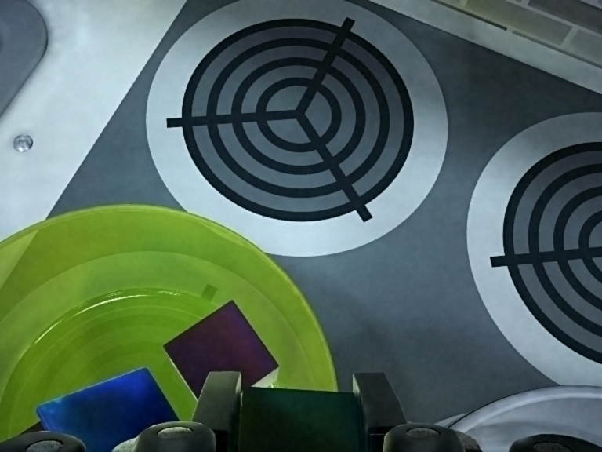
Query: what is distance of the spot at column 364, row 397 to the camera
A. 0.05 metres B. 0.22 metres C. 0.13 metres D. 0.08 metres
Result: C
Query: I want to know how far the spot at column 376, row 399 is from the camera.
A. 0.13 metres B. 0.26 metres C. 0.07 metres D. 0.03 metres
Result: A
Query: Depth of the spot at column 129, row 408 from the viewer?
A. 0.41 metres B. 0.12 metres C. 0.06 metres D. 0.22 metres
Result: D
Query: Estimate the distance that separates the spot at column 376, row 399 and the spot at column 129, row 408.
A. 0.05 metres B. 0.11 metres
Result: B
Query: Of the spot at column 487, row 434 and the spot at column 1, row 102, which sits deeper in the scene?
A. the spot at column 487, row 434 B. the spot at column 1, row 102
Result: B
Query: How far away does the spot at column 225, row 359 sit from the point where this was shot?
A. 0.07 metres B. 0.21 metres C. 0.10 metres D. 0.15 metres
Result: B
Query: Quick one: depth of the spot at column 255, row 252?
A. 0.21 metres B. 0.13 metres
Result: A
Query: Say how far the spot at column 487, row 434 is from the spot at column 1, row 102.
A. 0.21 metres B. 0.10 metres C. 0.46 metres
Result: A
